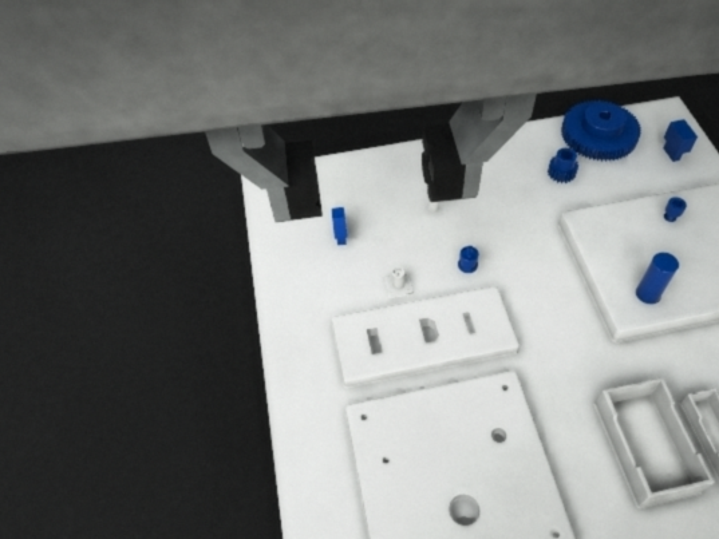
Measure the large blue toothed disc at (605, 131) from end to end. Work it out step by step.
True size ≈ 6.2 cm
Edge pixels: (563, 118), (637, 142)
Size in pixels = √((637 − 563)² + (142 − 118)²) = 78 px
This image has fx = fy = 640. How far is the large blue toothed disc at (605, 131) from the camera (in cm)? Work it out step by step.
Distance from the camera = focal length × true size / size in pixels = 640 × 6.2 / 78 = 50.9 cm
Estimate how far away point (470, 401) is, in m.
0.397
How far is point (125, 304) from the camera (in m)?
0.460
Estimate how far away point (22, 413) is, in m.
0.415
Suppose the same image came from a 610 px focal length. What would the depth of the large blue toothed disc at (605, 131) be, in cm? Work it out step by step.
Distance from the camera = focal length × true size / size in pixels = 610 × 6.2 / 78 = 48.5 cm
